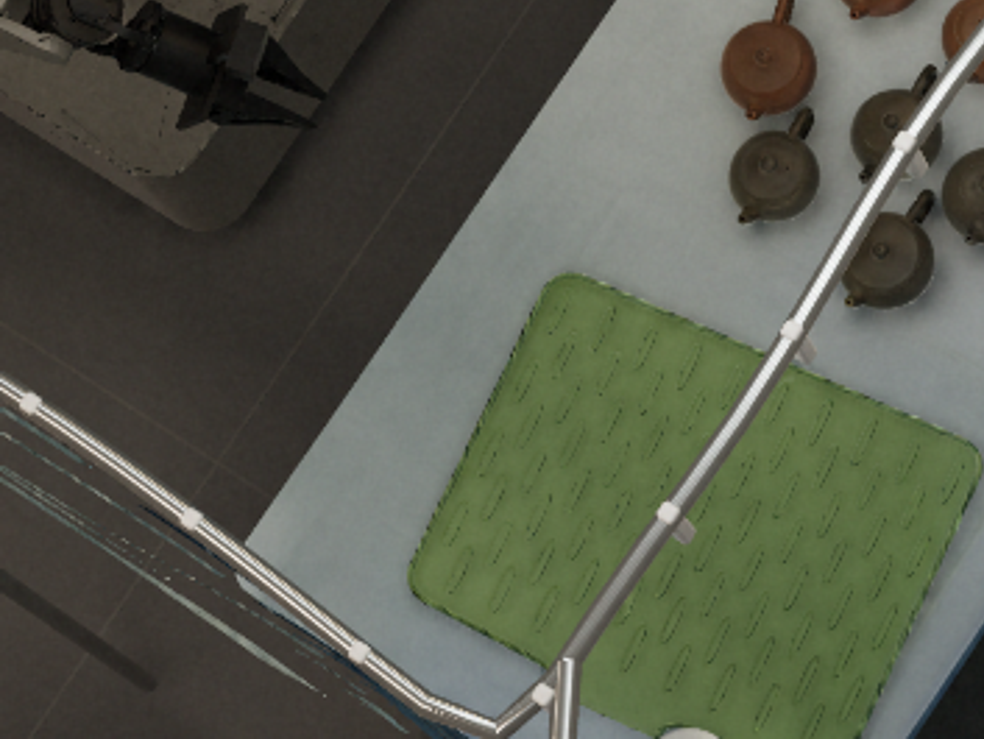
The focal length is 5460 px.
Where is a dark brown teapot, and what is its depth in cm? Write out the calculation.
Location: (748, 202)
Edges: (727, 170), (818, 161)
Span in the image = √((818 − 727)² + (170 − 161)²) = 91 px
Physical span ≈ 7.5 cm
Depth = focal length × physical span ÷ span in the image = 5460 × 7.5 ÷ 91 = 450.0 cm
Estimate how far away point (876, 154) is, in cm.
447.4
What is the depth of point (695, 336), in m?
4.493
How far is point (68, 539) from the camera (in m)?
5.295
